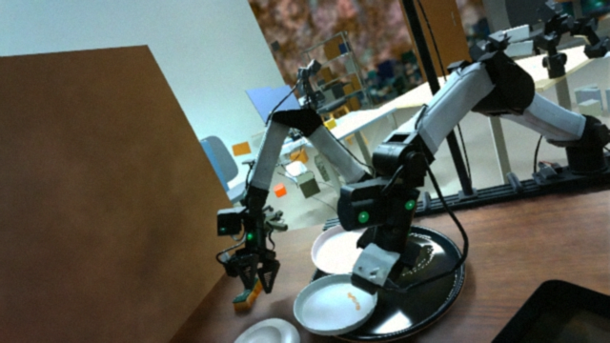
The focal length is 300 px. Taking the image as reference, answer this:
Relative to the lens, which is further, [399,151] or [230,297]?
[230,297]

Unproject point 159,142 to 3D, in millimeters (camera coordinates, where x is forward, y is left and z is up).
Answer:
(943, 461, 92)

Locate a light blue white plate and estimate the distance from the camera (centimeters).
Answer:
(323,303), 67.2 centimeters

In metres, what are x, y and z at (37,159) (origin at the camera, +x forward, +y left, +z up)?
(0.664, 0.596, 0.027)

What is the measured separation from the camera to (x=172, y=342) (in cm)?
82.0

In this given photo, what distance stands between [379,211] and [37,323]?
71.8 cm

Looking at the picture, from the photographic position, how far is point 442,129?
0.480 meters

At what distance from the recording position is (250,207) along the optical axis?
77.0 cm

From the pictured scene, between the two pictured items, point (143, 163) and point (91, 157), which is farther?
point (143, 163)

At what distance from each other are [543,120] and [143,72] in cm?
107.0

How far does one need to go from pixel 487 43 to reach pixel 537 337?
145.7 cm

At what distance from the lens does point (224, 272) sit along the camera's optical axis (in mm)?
1060

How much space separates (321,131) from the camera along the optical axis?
2.630 ft

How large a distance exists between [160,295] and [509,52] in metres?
1.789

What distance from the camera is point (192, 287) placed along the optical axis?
932 mm

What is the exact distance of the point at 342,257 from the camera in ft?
2.638

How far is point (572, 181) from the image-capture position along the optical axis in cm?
68.0

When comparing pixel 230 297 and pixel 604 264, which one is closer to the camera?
pixel 604 264
